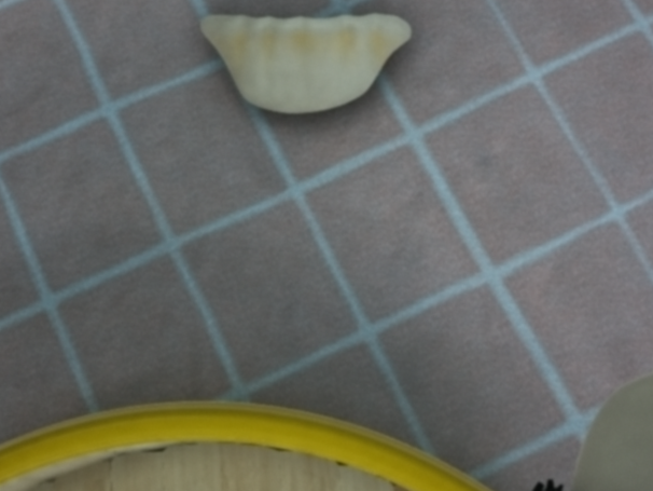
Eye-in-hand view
- estimated 3D distance, the white dumpling seen at [308, 56] to the bamboo steamer seen at [11, 486] (millimeters): 134
- the point at [156, 177] distance from lens (millimeters): 260
- the point at [331, 150] camera depth (millimeters): 263
- viewer distance to the point at [223, 212] (millimeters): 258
- Euclidean distance the point at [156, 177] to the point at [331, 150] (millimeters): 52
